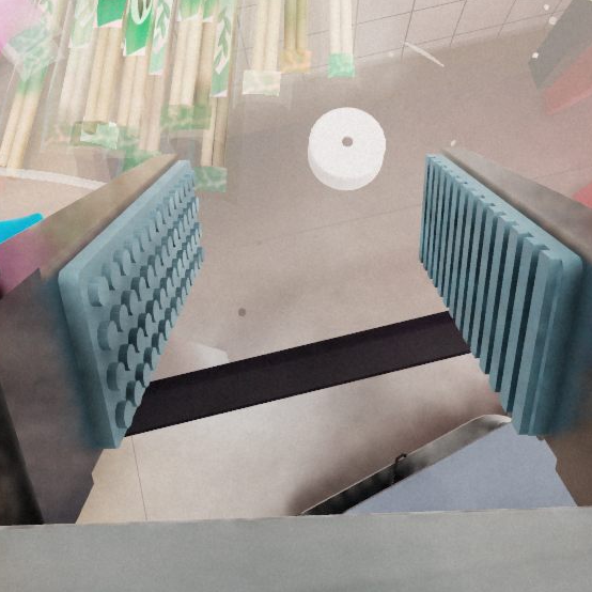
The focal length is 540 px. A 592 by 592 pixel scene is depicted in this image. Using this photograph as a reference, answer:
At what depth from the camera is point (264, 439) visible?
96.7 cm

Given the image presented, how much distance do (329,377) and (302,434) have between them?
80.6 centimetres

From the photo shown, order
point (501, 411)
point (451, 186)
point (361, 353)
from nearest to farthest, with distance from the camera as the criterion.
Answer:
point (451, 186), point (361, 353), point (501, 411)

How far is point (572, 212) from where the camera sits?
6.3 cm

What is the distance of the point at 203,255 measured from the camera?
4.42 inches

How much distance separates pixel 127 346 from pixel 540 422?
4.8 centimetres

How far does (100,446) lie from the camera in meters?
0.061

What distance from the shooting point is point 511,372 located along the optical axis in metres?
0.063

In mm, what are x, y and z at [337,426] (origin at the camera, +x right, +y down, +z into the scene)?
(74, 236, 968)

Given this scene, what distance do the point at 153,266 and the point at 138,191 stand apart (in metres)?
0.012

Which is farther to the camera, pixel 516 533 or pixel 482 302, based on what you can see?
pixel 482 302

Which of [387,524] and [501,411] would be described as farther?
[501,411]

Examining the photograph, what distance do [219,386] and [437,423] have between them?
847 millimetres

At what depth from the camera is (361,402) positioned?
3.197 feet

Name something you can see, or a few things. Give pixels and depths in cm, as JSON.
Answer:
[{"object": "white bottle cap", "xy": [324, 150], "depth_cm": 20.6}, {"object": "wrapped chopsticks", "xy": [269, 58], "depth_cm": 21.4}]

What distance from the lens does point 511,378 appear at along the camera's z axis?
0.063 metres

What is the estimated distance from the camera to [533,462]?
0.688m

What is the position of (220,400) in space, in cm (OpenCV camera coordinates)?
(-2.6, 3.7, 19.1)
